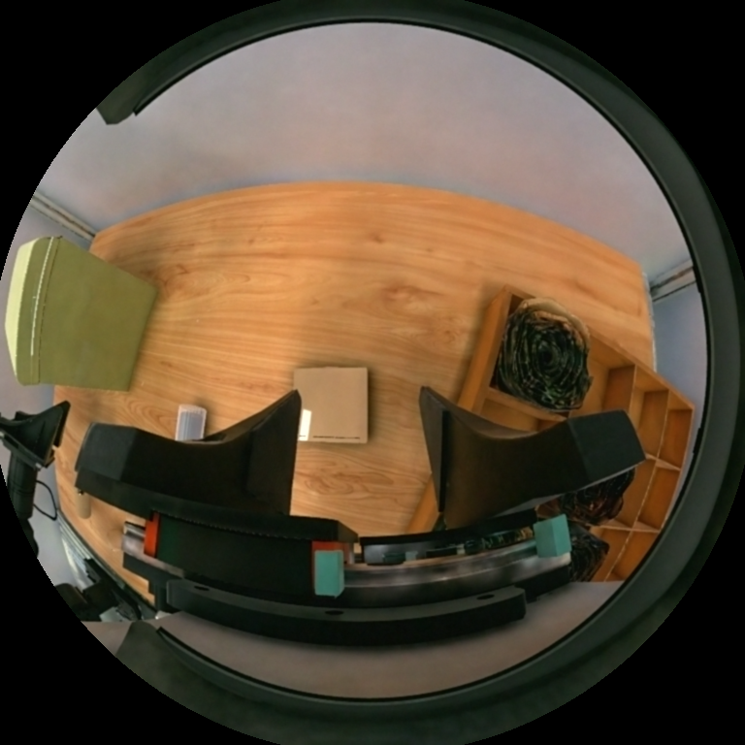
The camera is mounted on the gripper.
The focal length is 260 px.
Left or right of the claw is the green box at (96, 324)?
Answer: Left
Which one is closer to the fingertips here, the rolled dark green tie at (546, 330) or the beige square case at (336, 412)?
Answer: The beige square case
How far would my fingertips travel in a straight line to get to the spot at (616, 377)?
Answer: 279 mm
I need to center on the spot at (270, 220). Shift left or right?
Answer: Left
